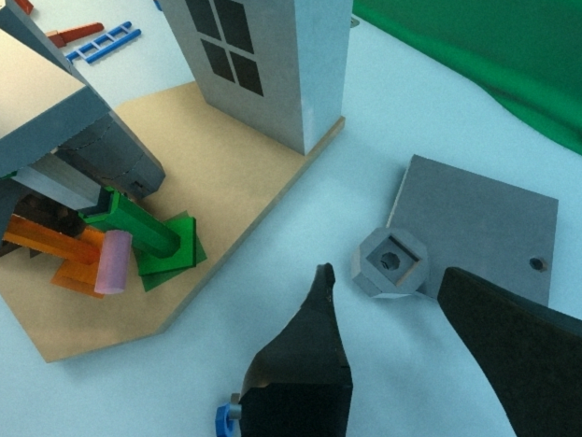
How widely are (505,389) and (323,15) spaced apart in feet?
0.605

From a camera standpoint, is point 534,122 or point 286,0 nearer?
point 286,0

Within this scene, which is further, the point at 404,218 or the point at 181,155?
the point at 181,155

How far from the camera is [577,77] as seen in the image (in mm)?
185

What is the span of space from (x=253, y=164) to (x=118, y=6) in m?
0.394

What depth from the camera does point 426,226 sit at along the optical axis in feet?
0.516

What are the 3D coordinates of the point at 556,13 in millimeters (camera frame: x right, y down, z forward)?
(196, -150, 181)

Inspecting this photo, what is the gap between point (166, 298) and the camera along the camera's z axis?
0.512 feet

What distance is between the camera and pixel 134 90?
11.10 inches

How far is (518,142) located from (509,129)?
0.049ft

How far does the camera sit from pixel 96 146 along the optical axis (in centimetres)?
14.9

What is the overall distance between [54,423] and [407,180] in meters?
0.277

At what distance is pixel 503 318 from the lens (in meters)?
0.083

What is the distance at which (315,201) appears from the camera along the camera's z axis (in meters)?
0.193

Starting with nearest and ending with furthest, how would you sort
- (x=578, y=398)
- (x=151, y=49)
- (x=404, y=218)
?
1. (x=578, y=398)
2. (x=404, y=218)
3. (x=151, y=49)

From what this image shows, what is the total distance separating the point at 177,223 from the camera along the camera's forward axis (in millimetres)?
176

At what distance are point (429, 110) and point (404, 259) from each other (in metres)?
0.163

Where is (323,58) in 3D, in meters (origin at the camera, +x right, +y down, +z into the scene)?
(0.020, -0.096, 0.149)

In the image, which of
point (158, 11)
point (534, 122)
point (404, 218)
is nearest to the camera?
point (404, 218)

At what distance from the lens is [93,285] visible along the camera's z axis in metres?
0.161

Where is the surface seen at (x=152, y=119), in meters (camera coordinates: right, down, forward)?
(-0.133, -0.094, 0.238)

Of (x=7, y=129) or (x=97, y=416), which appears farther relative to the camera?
(x=97, y=416)

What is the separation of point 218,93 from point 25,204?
6.31 inches
